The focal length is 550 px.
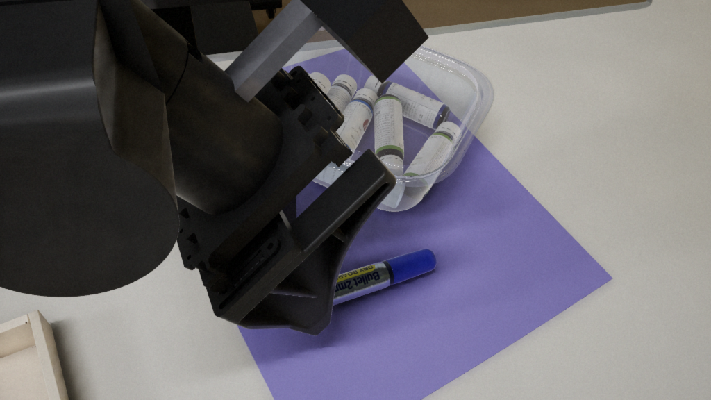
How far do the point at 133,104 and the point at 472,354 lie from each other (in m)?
0.290

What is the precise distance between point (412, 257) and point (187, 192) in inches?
7.83

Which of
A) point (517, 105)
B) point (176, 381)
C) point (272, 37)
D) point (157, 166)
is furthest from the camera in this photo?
point (517, 105)

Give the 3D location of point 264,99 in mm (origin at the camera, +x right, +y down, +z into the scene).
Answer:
(-45, -50, 276)

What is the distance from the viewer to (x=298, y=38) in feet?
0.754

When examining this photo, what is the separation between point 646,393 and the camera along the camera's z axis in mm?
368

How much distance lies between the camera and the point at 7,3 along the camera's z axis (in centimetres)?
14.5

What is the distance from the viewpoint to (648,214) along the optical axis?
0.464 m

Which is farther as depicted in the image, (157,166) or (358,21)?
(358,21)

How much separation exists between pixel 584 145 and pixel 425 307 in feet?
0.769

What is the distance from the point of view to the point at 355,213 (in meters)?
0.255

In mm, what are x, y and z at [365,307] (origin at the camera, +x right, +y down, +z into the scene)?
(7, 75, 389)

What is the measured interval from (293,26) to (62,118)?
4.87 inches

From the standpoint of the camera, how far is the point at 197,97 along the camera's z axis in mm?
214

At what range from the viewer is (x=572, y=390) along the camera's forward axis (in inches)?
14.39

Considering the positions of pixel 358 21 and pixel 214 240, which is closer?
pixel 358 21

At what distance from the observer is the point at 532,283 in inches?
16.18
